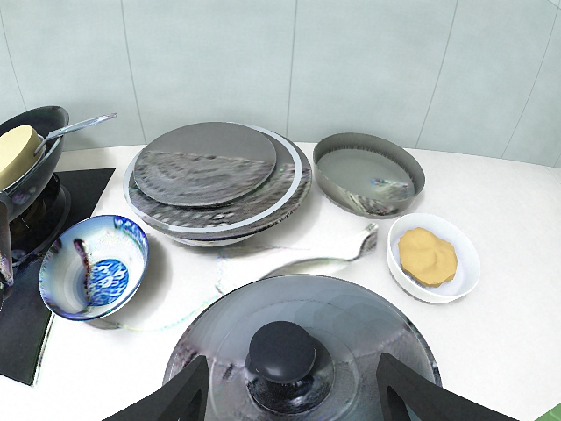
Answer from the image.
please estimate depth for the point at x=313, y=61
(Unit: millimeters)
471
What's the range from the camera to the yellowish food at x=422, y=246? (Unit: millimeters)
370
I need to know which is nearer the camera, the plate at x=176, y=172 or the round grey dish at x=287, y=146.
plate
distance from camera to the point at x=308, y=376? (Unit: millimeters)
175
